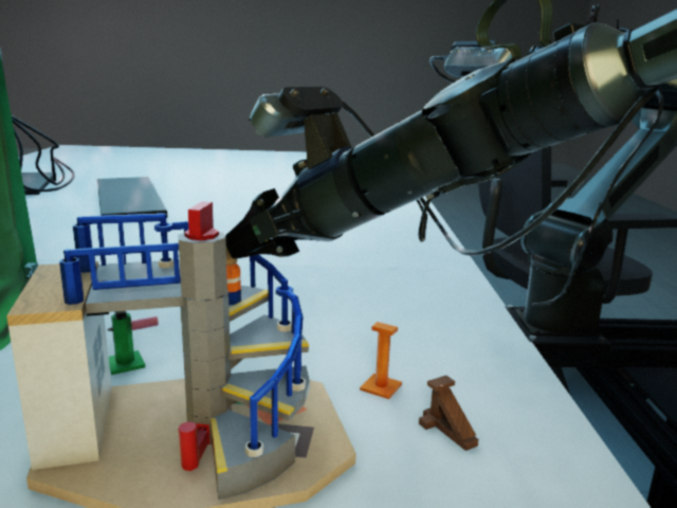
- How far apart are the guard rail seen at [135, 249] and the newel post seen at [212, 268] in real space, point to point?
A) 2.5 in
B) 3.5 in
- A
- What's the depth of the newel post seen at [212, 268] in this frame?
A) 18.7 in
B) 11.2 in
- A
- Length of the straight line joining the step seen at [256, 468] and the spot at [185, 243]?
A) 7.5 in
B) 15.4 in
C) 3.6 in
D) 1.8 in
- A
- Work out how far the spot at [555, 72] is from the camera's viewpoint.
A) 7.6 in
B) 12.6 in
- B
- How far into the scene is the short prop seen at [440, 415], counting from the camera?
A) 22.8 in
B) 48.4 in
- A
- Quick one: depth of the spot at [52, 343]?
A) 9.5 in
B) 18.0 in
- B
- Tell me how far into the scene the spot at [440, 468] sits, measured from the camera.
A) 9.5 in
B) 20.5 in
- B
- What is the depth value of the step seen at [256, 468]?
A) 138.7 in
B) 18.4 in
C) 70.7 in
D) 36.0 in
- B
